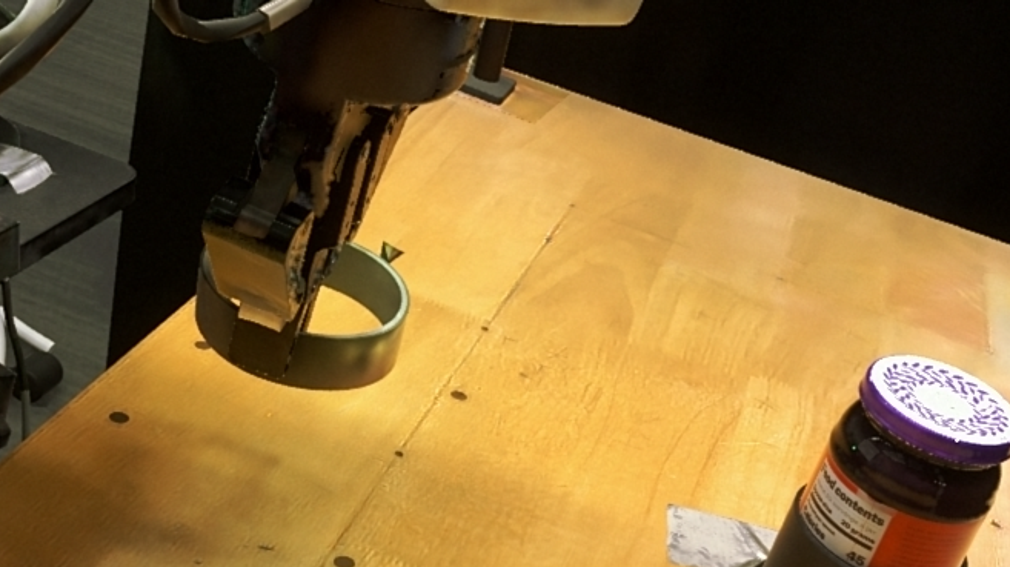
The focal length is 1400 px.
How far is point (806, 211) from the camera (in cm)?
108.5
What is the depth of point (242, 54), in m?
1.218
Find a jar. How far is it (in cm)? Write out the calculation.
Location: (857, 489)
Opposite edges: (816, 465), (974, 539)
Size in pixels = √((974 − 816)² + (539 − 465)²) = 174 px
True size ≈ 7.0 cm
Distance from the camera = focal length × true size ÷ size in pixels = 1400 × 7.0 ÷ 174 = 56.3 cm
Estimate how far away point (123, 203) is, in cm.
86.7
